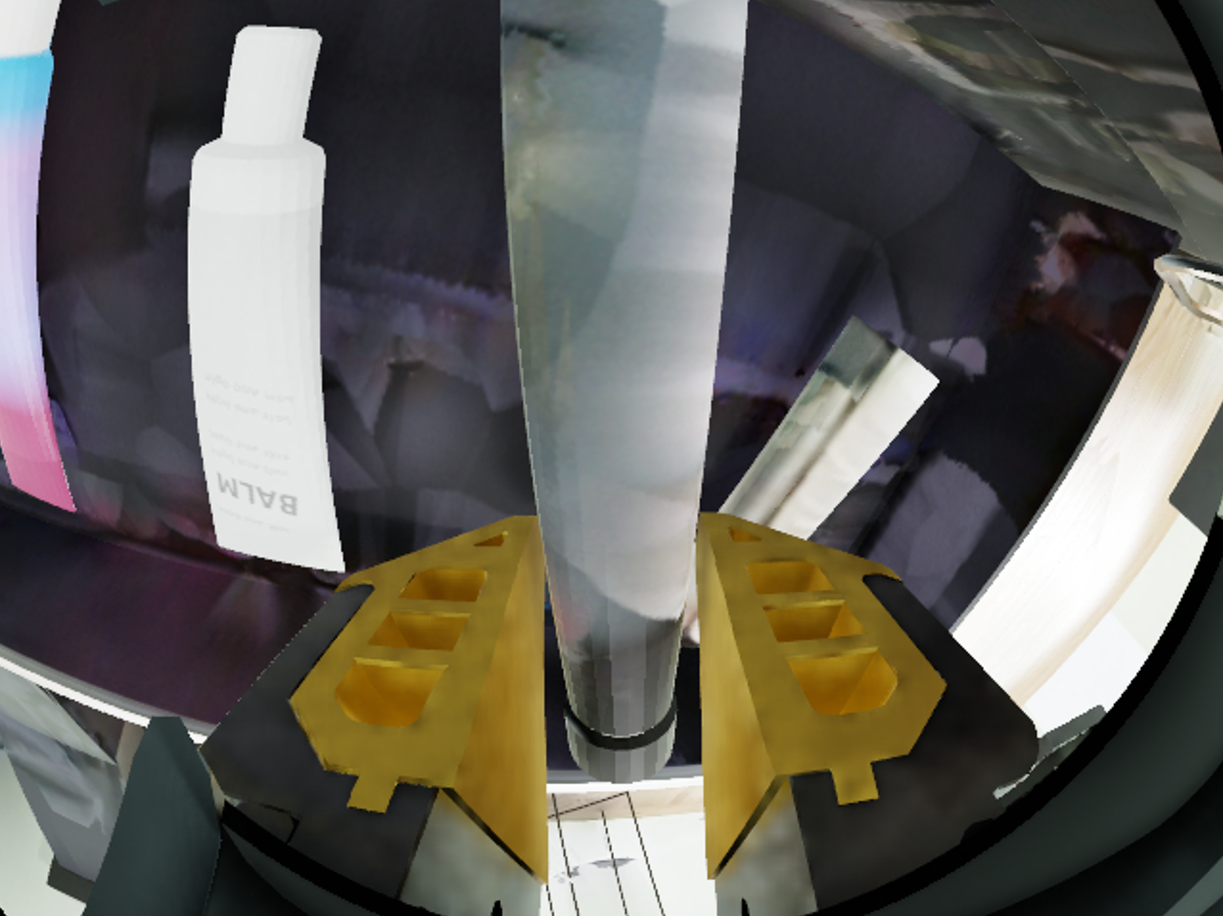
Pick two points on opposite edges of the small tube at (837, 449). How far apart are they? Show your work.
Physical span ≈ 2.6 cm
Edges: (786, 414), (866, 469)
Span in the image = √((866 - 786)² + (469 - 414)²) = 97 px
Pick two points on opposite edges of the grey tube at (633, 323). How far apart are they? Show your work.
Physical span ≈ 2.8 cm
Edges: (515, 323), (718, 323)
Span in the image = 718 - 515 = 203 px
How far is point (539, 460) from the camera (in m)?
0.081
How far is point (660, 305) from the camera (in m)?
0.072
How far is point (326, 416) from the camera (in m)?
0.123
